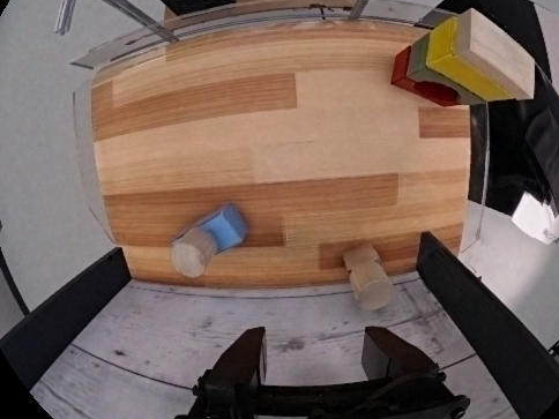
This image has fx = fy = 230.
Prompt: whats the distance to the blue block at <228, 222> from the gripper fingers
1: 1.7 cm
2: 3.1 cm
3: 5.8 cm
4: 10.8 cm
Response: 4

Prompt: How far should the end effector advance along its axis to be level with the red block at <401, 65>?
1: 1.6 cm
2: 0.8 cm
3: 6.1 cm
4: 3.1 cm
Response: 4

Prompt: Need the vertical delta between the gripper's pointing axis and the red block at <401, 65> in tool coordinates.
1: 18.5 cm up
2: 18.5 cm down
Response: 1

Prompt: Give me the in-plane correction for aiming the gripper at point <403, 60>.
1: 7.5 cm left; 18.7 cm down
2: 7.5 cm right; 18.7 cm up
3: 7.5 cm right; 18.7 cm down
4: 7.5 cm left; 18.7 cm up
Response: 2

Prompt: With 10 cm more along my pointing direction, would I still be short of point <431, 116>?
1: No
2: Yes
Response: 1

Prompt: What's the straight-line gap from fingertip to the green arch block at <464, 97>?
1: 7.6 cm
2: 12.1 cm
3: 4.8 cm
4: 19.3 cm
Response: 4

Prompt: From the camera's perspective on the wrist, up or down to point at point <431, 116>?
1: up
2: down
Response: 1

